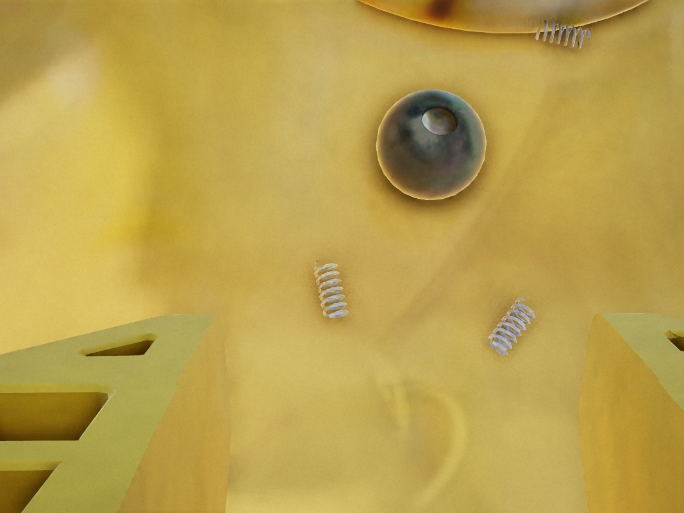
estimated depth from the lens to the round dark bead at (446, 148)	6.0 inches.
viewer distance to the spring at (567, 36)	7.1 inches.
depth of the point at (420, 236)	6.5 inches.
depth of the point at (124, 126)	6.6 inches.
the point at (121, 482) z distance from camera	2.0 inches.
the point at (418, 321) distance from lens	6.2 inches.
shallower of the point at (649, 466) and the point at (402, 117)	The point at (649, 466).
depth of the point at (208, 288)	6.2 inches.
